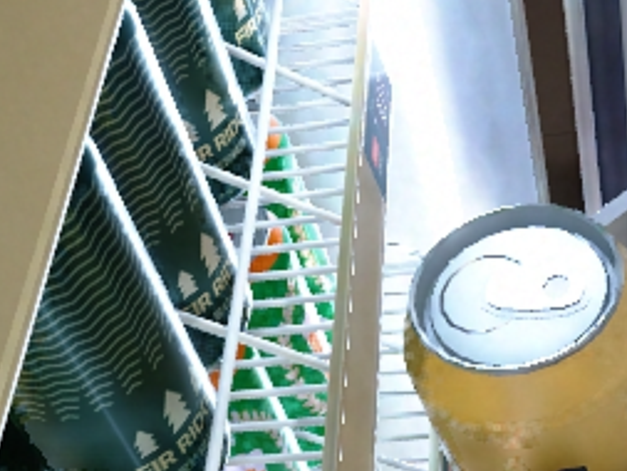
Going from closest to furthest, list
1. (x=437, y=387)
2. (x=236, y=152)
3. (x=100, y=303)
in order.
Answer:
1. (x=437, y=387)
2. (x=100, y=303)
3. (x=236, y=152)

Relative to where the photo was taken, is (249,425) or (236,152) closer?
(249,425)

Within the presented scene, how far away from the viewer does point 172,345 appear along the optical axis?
41.6 centimetres

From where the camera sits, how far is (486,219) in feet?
1.07

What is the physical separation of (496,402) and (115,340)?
0.462 ft

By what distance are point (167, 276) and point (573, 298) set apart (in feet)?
0.65

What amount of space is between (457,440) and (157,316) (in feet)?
0.42

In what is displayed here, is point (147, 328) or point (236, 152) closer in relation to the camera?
point (147, 328)

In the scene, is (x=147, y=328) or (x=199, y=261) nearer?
(x=147, y=328)

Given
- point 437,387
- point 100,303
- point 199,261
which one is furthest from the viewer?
point 199,261

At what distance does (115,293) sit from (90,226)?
0.03 metres

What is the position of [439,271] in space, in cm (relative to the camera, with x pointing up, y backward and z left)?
(-0.9, -32.5, -3.3)

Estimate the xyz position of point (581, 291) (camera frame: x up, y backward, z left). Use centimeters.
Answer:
(-1.3, -29.9, -6.4)

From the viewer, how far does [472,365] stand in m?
0.29

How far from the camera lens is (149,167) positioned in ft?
1.41

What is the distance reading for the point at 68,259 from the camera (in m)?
0.36

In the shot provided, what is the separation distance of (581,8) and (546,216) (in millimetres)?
361

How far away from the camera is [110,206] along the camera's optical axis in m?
0.38

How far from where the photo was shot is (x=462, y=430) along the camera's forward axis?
305mm

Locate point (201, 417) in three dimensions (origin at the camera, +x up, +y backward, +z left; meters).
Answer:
(-0.064, -0.440, 0.039)

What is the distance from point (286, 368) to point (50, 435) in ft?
0.76

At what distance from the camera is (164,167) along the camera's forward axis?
17.12 inches

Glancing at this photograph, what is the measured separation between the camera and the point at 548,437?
0.30m
